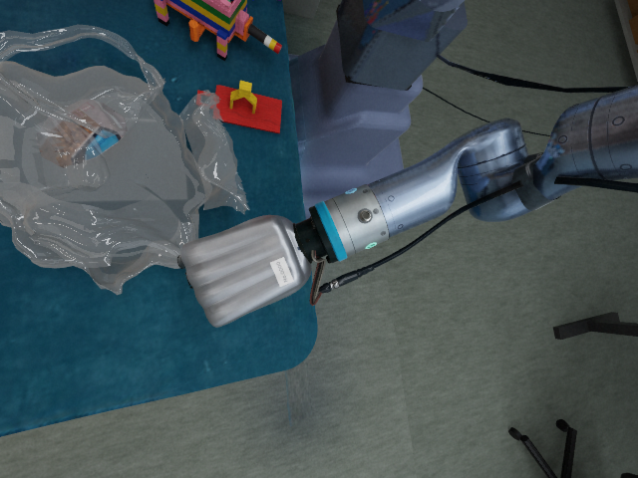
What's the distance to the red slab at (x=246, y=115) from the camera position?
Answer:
549 mm
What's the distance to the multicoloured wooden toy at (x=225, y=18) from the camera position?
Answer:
481 mm
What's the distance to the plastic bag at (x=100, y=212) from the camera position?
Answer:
301 mm
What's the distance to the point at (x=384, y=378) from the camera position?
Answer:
1350 mm
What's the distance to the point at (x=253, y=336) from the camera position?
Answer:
494 mm
